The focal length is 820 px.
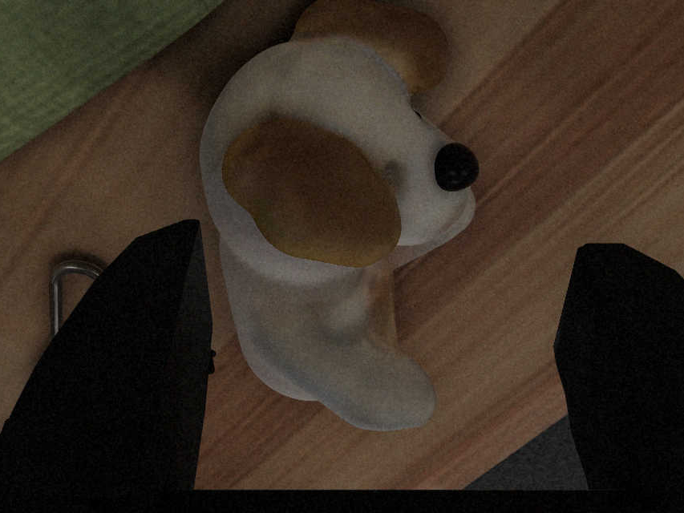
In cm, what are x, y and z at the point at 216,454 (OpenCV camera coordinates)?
(-3.1, 4.9, 20.3)

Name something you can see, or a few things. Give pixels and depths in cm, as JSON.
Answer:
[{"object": "silver metal pan", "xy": [53, 277], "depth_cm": 16.3}]

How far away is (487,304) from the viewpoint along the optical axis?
6.83 inches

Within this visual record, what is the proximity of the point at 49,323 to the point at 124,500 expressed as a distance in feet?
0.358

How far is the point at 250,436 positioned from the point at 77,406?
0.391ft

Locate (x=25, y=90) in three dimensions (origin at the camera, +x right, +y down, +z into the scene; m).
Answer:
(-0.051, -0.027, 0.131)

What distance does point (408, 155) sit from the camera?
118 millimetres

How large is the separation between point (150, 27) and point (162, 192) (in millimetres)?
38

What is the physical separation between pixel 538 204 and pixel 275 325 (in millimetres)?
57

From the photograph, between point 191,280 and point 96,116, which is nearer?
point 191,280

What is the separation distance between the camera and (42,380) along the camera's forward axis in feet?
0.283

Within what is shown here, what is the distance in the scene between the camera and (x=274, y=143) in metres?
0.107

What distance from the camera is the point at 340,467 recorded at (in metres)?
0.207

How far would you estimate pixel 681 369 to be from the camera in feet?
0.303

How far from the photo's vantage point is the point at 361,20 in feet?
0.402

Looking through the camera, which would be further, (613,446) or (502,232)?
(502,232)

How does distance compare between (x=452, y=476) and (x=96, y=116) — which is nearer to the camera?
(x=96, y=116)

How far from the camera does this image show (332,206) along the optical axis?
0.342ft
